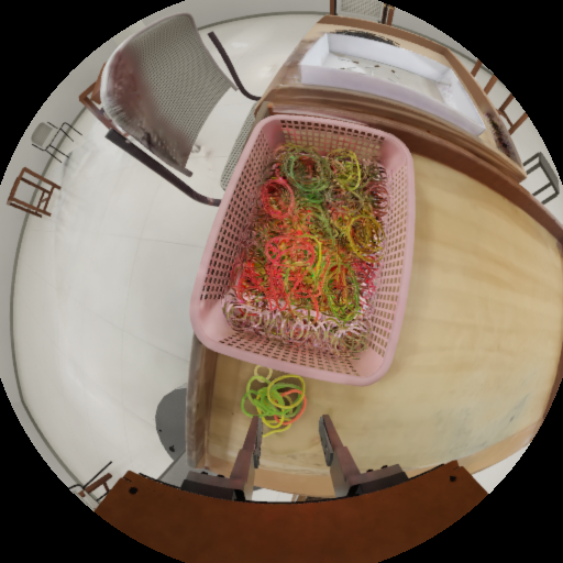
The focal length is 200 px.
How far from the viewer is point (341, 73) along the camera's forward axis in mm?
160

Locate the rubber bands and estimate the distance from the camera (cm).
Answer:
(319, 288), 17.1 cm

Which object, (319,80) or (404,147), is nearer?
(404,147)

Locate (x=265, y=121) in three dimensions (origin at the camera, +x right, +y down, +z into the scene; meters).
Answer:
(-0.016, -0.160, 0.161)

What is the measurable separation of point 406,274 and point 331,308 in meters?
0.068

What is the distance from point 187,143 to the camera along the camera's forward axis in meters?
0.401

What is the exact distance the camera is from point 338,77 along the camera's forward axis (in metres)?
0.169

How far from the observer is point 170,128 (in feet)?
1.130

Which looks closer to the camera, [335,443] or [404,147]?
[335,443]

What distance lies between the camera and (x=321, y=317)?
17.9 cm

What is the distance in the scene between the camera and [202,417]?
0.169m

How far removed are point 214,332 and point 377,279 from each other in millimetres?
150

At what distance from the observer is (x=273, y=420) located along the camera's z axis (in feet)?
0.575

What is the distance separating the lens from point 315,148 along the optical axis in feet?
0.623

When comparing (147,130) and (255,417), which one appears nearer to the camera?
(255,417)

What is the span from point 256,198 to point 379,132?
0.477 ft

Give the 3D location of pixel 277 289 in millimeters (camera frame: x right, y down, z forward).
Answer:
(-4, 8, 186)

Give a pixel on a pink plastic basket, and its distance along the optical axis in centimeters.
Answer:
(212, 318), 16.2 centimeters

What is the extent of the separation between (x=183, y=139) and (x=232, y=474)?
1.956 feet
